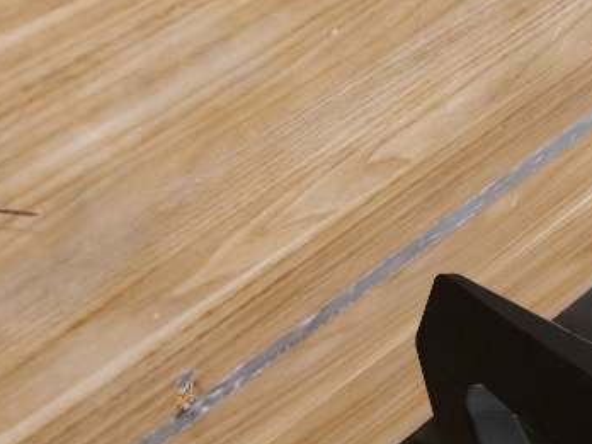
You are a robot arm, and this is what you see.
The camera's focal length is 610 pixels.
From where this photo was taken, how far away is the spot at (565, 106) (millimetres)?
Approximately 469 millimetres
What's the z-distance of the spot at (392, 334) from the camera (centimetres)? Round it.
Approximately 49 centimetres
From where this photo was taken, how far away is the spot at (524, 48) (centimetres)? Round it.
Approximately 39 centimetres
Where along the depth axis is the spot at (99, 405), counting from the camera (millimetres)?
Approximately 307 millimetres
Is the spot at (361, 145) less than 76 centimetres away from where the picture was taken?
Yes
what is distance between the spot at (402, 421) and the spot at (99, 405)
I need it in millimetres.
Approximately 355 millimetres
